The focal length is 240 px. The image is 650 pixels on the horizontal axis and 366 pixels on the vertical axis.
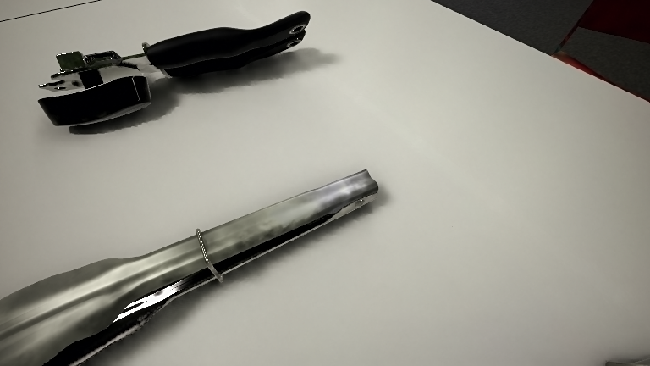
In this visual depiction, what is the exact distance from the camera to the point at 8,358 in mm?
87

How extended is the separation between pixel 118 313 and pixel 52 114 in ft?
0.556

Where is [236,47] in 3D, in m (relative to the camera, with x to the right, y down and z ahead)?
(-0.071, -0.108, 0.194)

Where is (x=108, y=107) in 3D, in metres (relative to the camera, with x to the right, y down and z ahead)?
(-0.158, -0.055, 0.177)

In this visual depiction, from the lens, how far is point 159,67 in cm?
19.1

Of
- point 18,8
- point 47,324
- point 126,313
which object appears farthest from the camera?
point 18,8

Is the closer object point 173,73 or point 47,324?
point 47,324

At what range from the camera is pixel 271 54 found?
23.6 cm

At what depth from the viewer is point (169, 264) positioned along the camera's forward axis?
0.105 metres

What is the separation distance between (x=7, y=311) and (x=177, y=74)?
0.189 m

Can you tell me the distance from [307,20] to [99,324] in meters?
0.234

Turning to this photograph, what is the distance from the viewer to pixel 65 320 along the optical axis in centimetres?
9.2

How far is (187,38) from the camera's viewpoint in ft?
0.597

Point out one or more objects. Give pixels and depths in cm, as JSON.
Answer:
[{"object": "black can opener", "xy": [103, 101], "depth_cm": 17.6}, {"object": "silver utensil", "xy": [125, 286], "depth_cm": 9.9}]

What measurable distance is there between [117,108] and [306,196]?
164 mm

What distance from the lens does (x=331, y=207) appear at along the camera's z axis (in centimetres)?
12.8

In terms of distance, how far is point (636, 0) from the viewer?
2.110ft

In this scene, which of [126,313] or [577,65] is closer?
[126,313]
